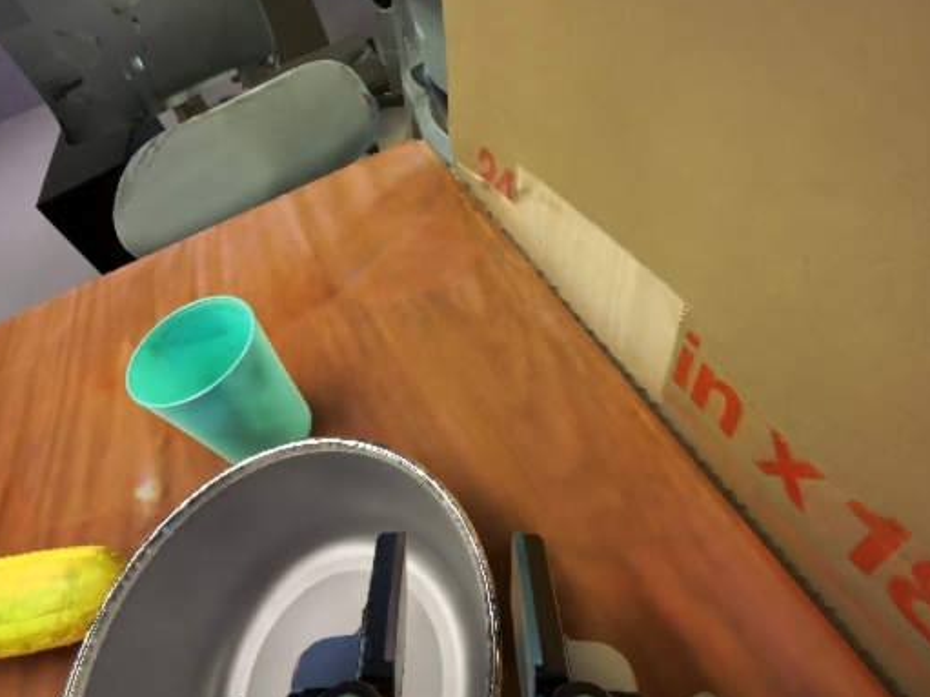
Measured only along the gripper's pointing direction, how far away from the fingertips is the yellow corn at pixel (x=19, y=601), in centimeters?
Something like 4.0 centimeters.
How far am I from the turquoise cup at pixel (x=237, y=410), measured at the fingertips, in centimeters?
About 10.5 centimeters straight-line.
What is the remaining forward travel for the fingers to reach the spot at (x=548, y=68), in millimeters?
That'd be 153 millimeters.
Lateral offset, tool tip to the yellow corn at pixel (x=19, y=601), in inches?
Probably 5.9 inches left.
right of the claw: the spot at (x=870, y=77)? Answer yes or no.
Yes
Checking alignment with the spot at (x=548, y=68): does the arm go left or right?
For the spot at (x=548, y=68), it's right.
